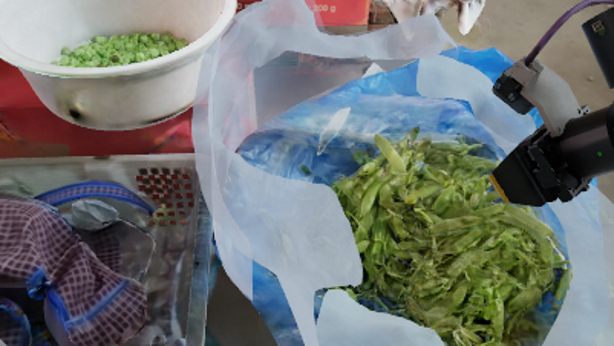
Which of the point at (574, 115) or the point at (530, 257) is the shorter distance from the camera?
=> point at (574, 115)
From the viewpoint of this shot, is the pea pod @ (441, 175) under 1000 mm away?
=> Yep
How far back from the lens is the point at (365, 265)? (Unit: mm) Digits only.
=> 572
Along the viewing direction, how far away is the point at (513, 241)? (Unit: mm) Digits only.
=> 551
What's the distance between the pea pod @ (441, 175) and the point at (365, 265)? (Unit: mm) Digits only.
=> 138
